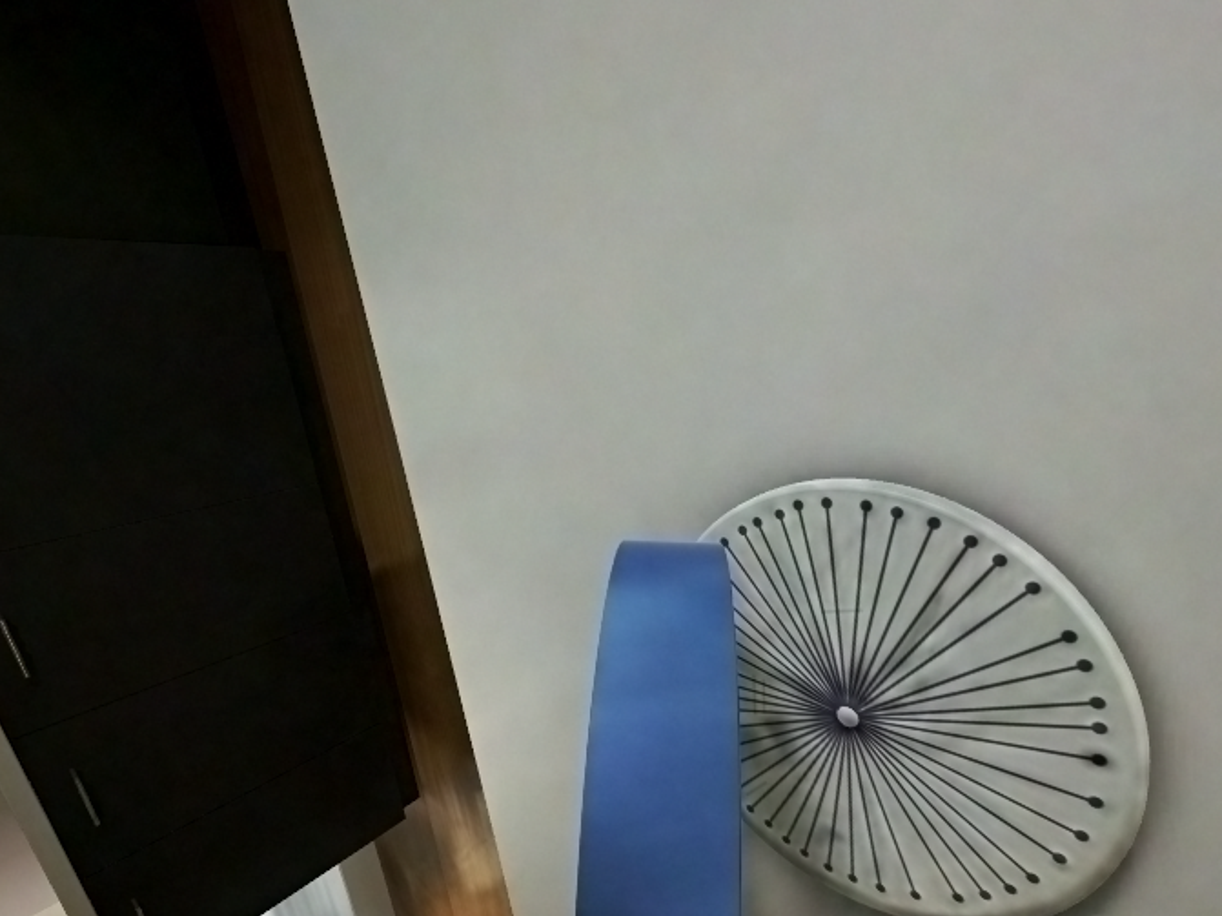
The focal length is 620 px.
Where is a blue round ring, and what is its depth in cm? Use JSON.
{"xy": [691, 760], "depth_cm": 7.1}
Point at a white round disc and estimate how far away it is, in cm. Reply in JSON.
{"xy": [926, 631], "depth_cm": 11.9}
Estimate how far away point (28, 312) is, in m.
1.328
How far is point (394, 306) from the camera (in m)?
0.208
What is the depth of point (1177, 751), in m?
0.106
